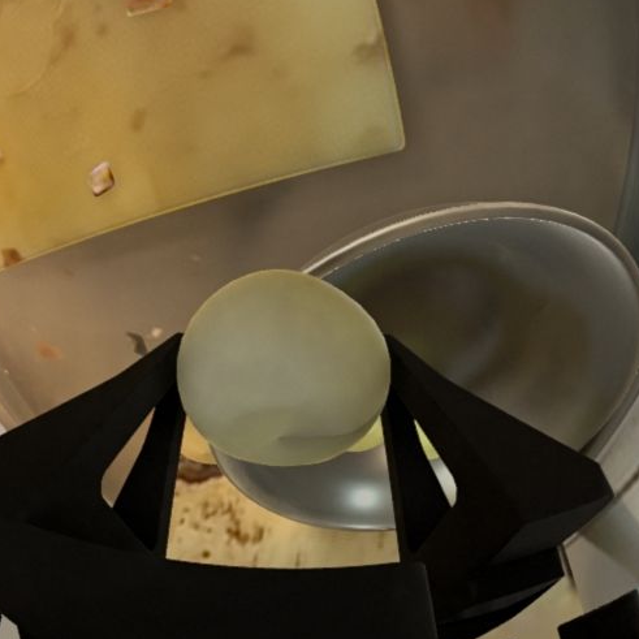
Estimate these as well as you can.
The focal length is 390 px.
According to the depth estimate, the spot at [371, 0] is thirteen centimetres from the camera.
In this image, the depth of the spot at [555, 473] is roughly five centimetres.
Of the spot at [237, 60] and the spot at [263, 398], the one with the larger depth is the spot at [237, 60].
